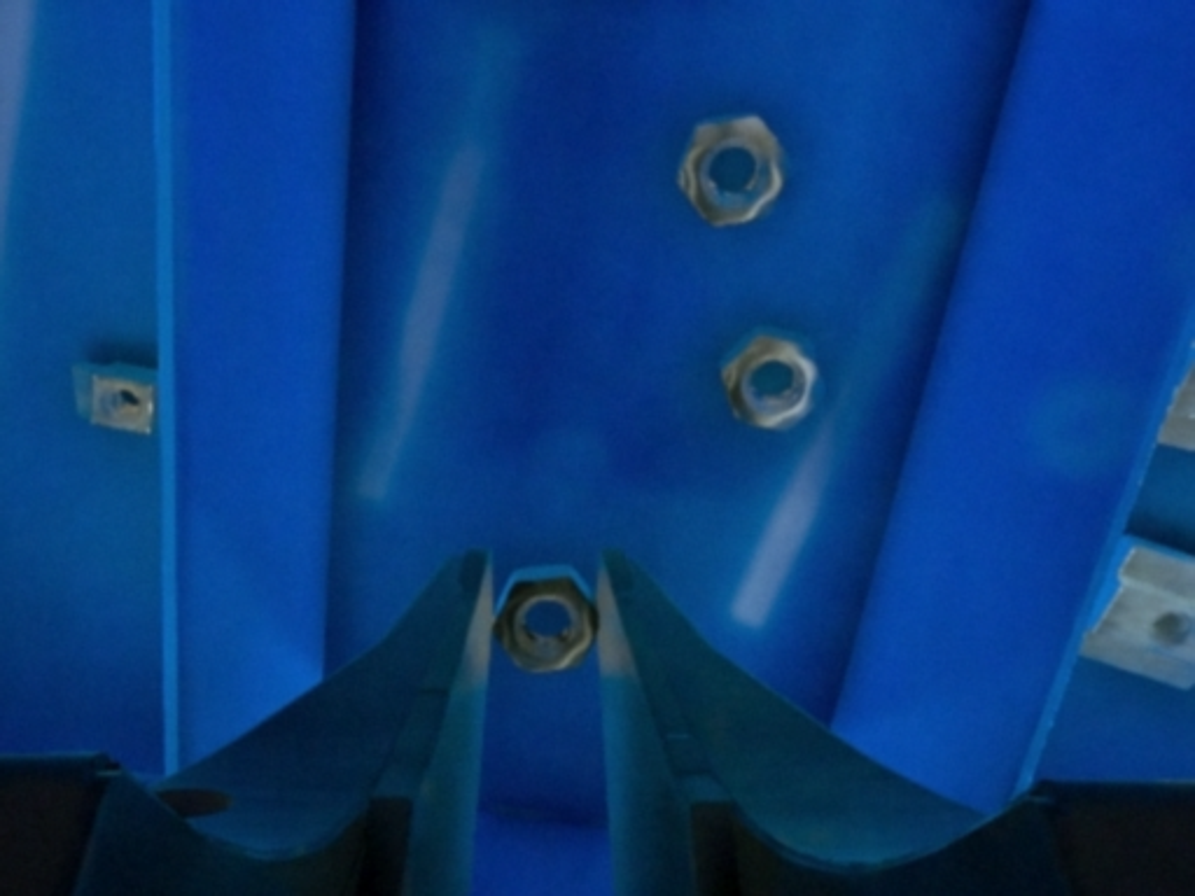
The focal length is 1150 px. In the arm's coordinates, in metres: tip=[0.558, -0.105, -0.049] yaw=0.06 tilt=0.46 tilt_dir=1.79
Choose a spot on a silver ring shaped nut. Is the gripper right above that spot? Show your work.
Silver ring shaped nut: at (743, 397)
Where the gripper would land: (563, 452)
Error right in the picture ≈ 0.025 m
Error up in the picture ≈ 0.012 m
Picture right, in the arm's axes = (cos(yaw), sin(yaw)) = (cos(0.06), sin(0.06)) = (0.998, 0.060)
Picture up, in the arm's axes = (-sin(yaw), cos(yaw)) = (-0.060, 0.998)
Move = error right × picture right + error up × picture up = 0.025 × (0.998, 0.060) + 0.012 × (-0.060, 0.998) = (0.024, 0.013) m
New position = tip + move = (0.558, -0.105) + (0.024, 0.013) = (0.582, -0.092) m
Length of the move = √(0.024² + 0.013²) = 0.027 m
Lined up (within 0.02 m)? 0.027 ≥ 0.02, so no
